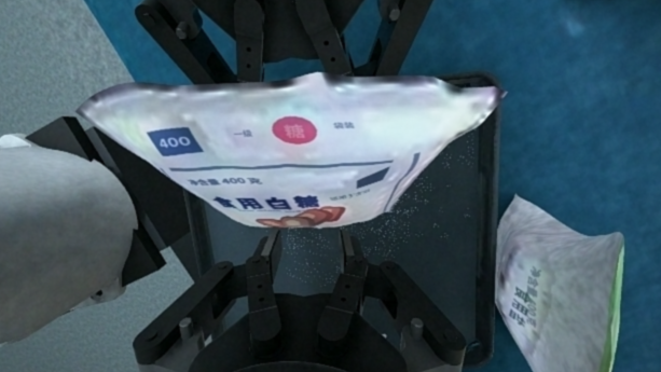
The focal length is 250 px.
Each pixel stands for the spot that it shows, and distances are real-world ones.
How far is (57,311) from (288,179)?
0.795 ft

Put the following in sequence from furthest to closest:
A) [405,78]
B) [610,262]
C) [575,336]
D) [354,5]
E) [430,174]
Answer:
1. [430,174]
2. [575,336]
3. [610,262]
4. [354,5]
5. [405,78]

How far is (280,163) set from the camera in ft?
0.337

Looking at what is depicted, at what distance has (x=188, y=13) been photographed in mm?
114

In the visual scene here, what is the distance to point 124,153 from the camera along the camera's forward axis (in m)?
0.258

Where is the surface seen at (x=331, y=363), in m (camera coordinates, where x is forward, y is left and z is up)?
(0.097, 0.000, -0.066)

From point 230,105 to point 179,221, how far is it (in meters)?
0.268

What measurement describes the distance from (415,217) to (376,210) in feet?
0.324

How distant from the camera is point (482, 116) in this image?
0.096m

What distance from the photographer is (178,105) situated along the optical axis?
80 millimetres

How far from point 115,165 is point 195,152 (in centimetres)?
22.1

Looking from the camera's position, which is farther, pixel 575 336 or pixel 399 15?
pixel 575 336

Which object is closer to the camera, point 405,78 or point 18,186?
point 405,78

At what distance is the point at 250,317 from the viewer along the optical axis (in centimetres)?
10.5

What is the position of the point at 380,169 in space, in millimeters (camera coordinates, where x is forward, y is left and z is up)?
(110, -21, 7)

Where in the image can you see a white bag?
(292, 128)

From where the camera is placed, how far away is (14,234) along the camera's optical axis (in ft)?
0.532

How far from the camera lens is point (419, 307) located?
0.403ft
